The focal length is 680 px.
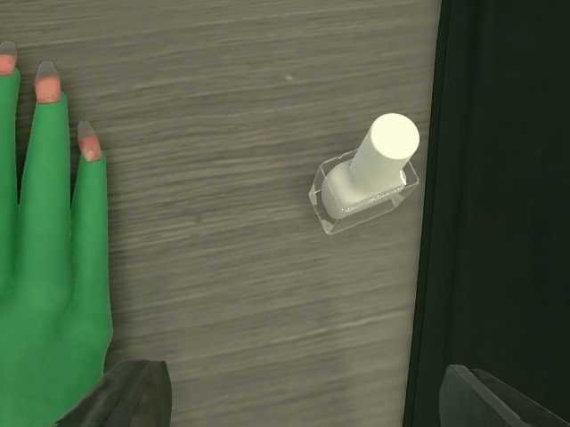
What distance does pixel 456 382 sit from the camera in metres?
0.11

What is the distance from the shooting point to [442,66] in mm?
294

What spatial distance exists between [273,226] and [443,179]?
7.2cm

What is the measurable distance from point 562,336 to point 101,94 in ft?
0.67

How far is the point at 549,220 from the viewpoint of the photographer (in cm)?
27.5

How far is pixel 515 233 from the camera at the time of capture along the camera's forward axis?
0.879 ft

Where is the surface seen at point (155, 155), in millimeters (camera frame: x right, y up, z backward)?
(-51, 23, -268)

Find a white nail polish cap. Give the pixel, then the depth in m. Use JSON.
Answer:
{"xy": [400, 133], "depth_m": 0.212}

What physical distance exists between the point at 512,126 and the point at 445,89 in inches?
1.25

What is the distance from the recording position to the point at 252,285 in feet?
0.84

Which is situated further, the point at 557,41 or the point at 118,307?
the point at 557,41

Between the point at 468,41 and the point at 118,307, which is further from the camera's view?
the point at 468,41

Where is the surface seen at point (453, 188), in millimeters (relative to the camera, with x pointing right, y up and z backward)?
(68, 10, -274)

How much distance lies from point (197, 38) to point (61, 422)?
0.23 m

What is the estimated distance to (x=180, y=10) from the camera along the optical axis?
28.9 centimetres

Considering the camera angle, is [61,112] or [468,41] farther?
[468,41]

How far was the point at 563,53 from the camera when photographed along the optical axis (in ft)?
0.99

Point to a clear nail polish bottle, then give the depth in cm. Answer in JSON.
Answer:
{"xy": [335, 186], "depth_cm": 23.9}

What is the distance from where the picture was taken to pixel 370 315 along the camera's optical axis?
0.26 meters
